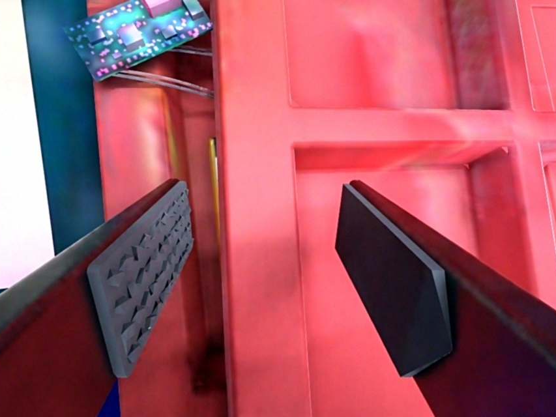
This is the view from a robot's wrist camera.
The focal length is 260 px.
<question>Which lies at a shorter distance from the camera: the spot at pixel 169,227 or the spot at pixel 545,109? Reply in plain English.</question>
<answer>The closer one is the spot at pixel 169,227.</answer>
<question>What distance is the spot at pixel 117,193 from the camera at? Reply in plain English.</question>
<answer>It's 4.0 inches away.</answer>
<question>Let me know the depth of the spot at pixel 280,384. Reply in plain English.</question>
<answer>Roughly 3.4 inches from the viewpoint.</answer>
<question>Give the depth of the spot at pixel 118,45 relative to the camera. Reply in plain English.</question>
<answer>It's roughly 3.9 inches from the lens.</answer>
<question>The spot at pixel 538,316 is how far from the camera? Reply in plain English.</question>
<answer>It's 1.3 inches away.</answer>
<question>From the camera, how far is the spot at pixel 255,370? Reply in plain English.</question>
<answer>3.3 inches.</answer>
